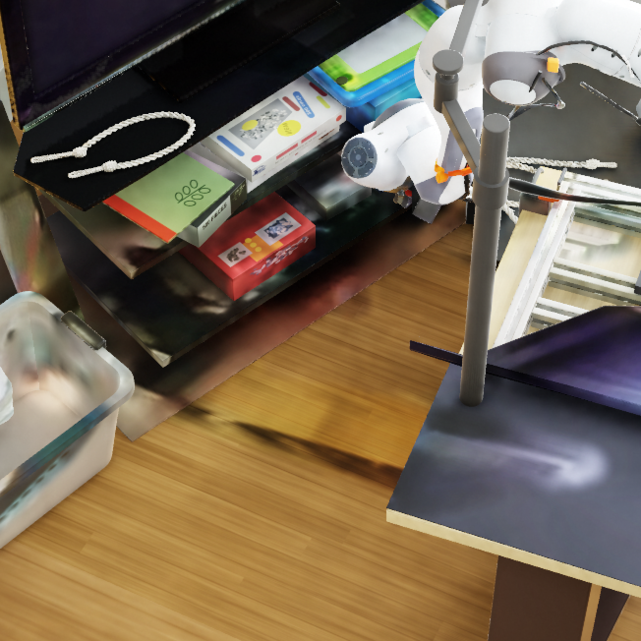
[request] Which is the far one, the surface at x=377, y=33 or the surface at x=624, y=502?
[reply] The surface at x=377, y=33 is the farther one.
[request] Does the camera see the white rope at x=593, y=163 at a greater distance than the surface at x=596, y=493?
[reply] yep
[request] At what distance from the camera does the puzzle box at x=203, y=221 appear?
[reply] The camera is 12.0 feet from the puzzle box at x=203, y=221.
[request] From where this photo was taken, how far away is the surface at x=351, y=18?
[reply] I'd estimate 12.3 feet.
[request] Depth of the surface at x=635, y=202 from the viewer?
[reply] Maybe 10.2 feet.
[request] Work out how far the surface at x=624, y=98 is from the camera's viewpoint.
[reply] It's about 12.3 feet away.
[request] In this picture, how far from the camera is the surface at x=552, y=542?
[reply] The surface at x=552, y=542 sits about 9.1 feet away.
